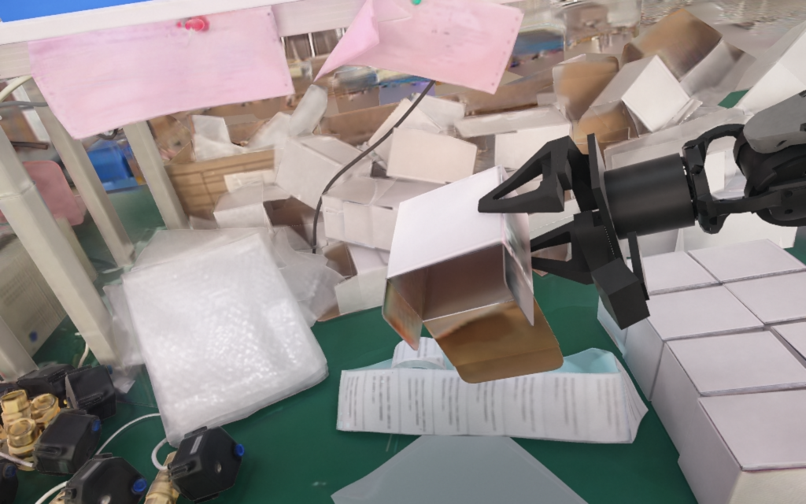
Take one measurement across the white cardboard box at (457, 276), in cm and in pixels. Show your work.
Actual span: about 19.9 cm
Edge pixels: (436, 189), (483, 381)
Span in pixels = sqrt((483 - 436)^2 + (381 - 189)^2) = 198 px
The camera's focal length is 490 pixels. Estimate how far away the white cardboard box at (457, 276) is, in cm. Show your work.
Distance from the camera = focal length * actual span / span in pixels = 490 * 19.9 / 198 = 49.2 cm
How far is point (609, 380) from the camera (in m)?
0.538
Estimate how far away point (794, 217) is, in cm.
33.0
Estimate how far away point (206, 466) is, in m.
0.518
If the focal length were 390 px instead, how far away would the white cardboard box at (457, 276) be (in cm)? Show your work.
Distance from the camera = focal length * actual span / span in pixels = 390 * 19.9 / 198 = 39.2 cm
